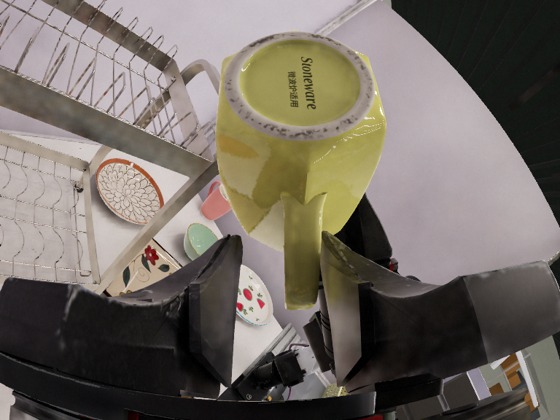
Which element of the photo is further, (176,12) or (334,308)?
(176,12)

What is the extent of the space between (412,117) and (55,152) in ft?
3.041

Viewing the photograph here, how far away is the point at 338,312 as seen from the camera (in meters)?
0.098

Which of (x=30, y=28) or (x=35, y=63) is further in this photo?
(x=35, y=63)

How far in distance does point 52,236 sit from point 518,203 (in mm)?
1177

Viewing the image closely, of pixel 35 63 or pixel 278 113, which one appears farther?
pixel 35 63

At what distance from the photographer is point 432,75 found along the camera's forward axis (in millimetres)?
746

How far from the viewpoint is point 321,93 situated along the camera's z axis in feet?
0.304

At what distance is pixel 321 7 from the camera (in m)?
0.764

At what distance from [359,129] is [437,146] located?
819 mm

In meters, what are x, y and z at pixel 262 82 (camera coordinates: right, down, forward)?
(-0.006, -0.045, 0.094)

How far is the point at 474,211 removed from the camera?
72.2 cm

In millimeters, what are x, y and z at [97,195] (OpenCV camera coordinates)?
(-431, -34, 589)

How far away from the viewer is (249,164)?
0.100 m

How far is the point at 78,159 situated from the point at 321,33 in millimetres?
836

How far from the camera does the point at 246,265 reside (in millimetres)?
1000

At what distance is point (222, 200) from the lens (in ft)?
2.883
